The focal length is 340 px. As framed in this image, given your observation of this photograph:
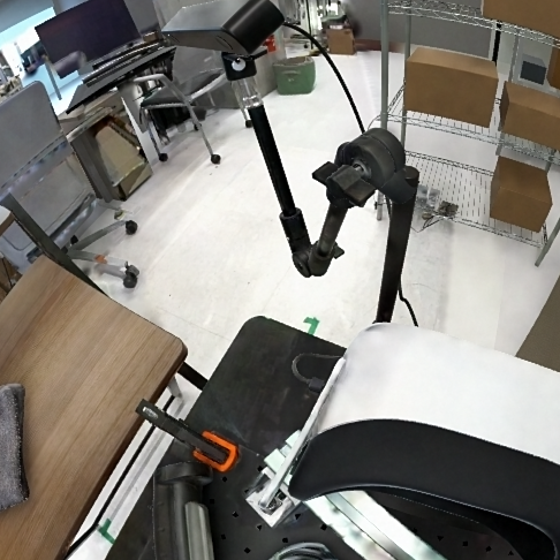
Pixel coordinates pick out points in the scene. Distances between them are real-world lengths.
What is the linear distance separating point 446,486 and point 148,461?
111.8cm

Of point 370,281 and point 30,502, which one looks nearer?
point 30,502

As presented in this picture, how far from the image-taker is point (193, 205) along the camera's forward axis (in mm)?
1764

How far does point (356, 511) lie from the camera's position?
214 mm

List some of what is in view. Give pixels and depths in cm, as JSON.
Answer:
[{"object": "headset", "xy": [499, 443], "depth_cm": 12.1}]

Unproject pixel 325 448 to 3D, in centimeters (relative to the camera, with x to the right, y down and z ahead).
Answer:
(2.1, 8.2, 14.8)

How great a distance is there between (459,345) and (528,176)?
1.421 metres

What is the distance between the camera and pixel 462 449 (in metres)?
0.125

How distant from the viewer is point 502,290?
112.8cm

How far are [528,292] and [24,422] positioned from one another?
1565 millimetres

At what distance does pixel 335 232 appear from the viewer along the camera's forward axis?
271mm

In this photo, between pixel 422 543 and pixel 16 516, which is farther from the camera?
pixel 16 516

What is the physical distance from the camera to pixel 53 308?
0.472 m

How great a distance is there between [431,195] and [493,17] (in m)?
0.800

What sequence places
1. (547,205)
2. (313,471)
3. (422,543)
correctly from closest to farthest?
1. (313,471)
2. (422,543)
3. (547,205)

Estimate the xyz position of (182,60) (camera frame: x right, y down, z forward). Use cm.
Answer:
(-55.5, -120.8, 153.7)

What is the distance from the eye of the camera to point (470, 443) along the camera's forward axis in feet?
0.413

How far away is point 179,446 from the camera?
307 mm
